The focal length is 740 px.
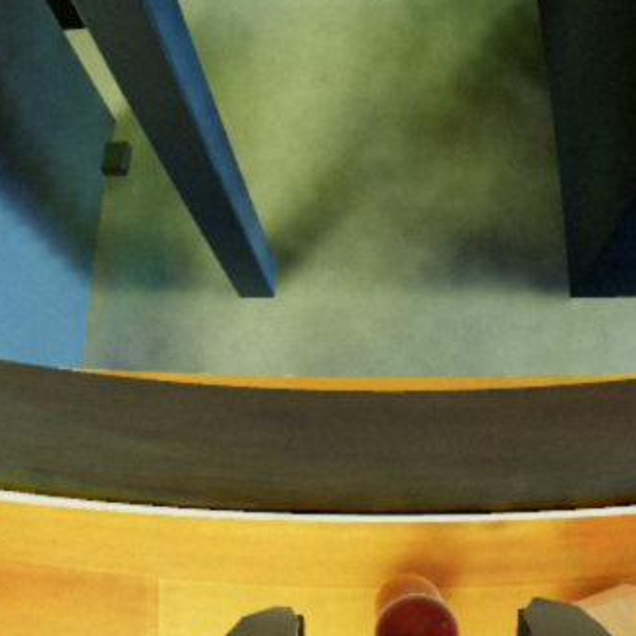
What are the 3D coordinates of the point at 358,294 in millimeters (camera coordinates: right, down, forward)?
(44, -25, 798)

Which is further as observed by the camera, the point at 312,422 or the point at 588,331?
the point at 588,331

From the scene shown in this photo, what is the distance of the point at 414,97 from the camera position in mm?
860

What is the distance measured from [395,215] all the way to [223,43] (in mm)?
327

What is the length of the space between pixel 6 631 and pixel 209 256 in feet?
2.084

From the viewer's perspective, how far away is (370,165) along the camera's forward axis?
839 millimetres

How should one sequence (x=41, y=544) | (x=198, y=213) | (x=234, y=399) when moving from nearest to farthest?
(x=234, y=399), (x=41, y=544), (x=198, y=213)

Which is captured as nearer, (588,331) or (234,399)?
(234,399)

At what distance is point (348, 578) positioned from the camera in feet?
0.690

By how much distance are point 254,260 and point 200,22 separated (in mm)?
415

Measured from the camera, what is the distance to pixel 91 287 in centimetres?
82.6

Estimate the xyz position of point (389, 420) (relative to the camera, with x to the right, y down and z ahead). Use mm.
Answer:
(2, 3, 23)

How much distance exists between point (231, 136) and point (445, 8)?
1.070ft

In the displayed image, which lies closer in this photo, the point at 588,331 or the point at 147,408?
the point at 147,408

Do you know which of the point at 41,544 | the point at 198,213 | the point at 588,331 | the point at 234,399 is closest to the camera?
the point at 234,399

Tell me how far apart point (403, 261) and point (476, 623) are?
0.621 meters

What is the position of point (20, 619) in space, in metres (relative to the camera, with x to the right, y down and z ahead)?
(-0.096, 0.097, 0.214)

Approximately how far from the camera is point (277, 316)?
799 mm

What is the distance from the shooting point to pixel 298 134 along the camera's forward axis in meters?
0.858

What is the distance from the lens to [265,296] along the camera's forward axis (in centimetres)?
80.0

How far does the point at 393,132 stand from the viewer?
0.849 m

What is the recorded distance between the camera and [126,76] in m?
0.401

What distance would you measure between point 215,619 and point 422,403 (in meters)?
0.213
